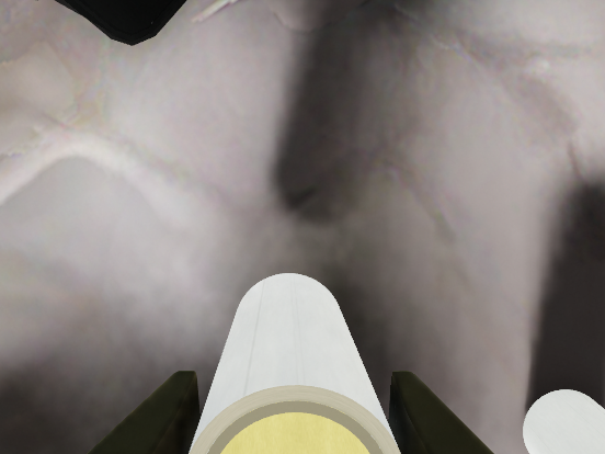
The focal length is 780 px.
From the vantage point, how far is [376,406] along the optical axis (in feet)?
0.35

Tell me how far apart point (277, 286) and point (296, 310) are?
0.03 metres

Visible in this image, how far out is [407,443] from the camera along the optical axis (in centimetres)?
9.7

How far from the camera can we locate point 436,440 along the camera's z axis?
3.41 inches

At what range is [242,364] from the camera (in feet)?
0.38

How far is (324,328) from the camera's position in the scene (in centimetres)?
14.0

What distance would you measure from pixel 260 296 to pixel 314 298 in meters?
0.01

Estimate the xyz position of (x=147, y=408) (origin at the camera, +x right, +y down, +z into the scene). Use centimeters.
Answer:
(-1.9, 2.2, 9.7)

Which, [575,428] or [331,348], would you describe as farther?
[575,428]

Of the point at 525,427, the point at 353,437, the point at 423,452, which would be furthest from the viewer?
the point at 525,427

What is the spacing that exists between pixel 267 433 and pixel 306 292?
3.6 centimetres

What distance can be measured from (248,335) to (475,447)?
0.06 metres

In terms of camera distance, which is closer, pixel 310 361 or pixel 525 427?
pixel 310 361

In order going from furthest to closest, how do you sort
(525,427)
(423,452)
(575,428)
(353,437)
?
1. (525,427)
2. (575,428)
3. (353,437)
4. (423,452)

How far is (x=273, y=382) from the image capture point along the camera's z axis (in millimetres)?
100

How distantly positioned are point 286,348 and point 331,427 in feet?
0.13

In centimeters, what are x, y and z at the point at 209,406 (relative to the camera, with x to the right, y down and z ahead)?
(-1.3, 2.5, 10.9)

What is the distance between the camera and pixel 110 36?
0.25 metres

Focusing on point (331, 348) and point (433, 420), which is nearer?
point (433, 420)

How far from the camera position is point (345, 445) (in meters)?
0.14

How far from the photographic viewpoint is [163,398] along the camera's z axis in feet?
0.33

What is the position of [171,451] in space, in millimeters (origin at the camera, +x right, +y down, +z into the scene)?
(-16, 27, 93)
